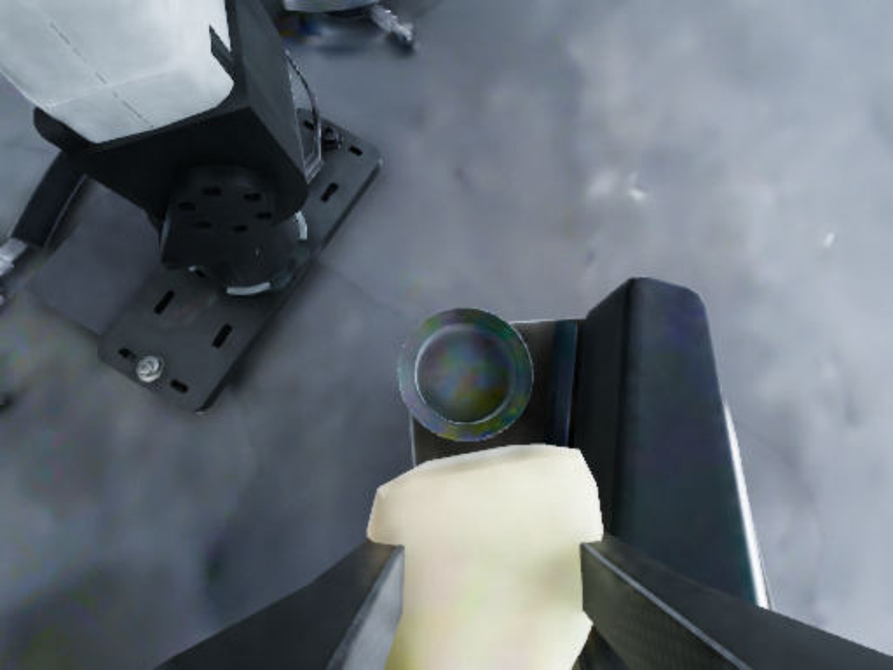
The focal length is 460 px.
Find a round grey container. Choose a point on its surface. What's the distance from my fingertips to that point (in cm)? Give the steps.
Where the fingertips would meet: pixel (482, 547), depth ≈ 8.8 cm
Round grey container: pixel (461, 360), depth ≈ 15.2 cm
Forward = object depth - fingertip depth = 15.2 - 8.8 = 6.4 cm
Right of the fingertips ≈ -0.2 cm
Down from the fingertips ≈ -3.2 cm
Straight-line distance = √(forward² + right² + down²) = √(6.4² + (-0.2)² + (-3.2)²) = 7.2 cm
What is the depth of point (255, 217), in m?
0.182
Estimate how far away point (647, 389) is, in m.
0.120
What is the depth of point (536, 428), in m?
0.151
